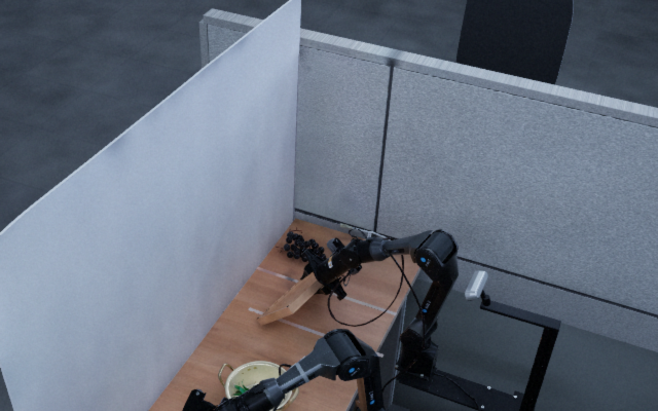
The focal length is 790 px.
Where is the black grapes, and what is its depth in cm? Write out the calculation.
Position in the image: (291, 235)
Endpoints: (297, 258), (312, 238)
Apparent size = √((312 − 297)² + (258 − 238)²) = 25 px
Real size ≈ 7.8 cm
Distance = focal length × real size / apparent size = 790 × 7.8 / 25 = 246.5 cm
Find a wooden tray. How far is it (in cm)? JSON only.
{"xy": [309, 287], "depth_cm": 216.4}
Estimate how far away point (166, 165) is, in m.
1.705
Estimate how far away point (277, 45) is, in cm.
206.8
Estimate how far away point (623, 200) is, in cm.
210.4
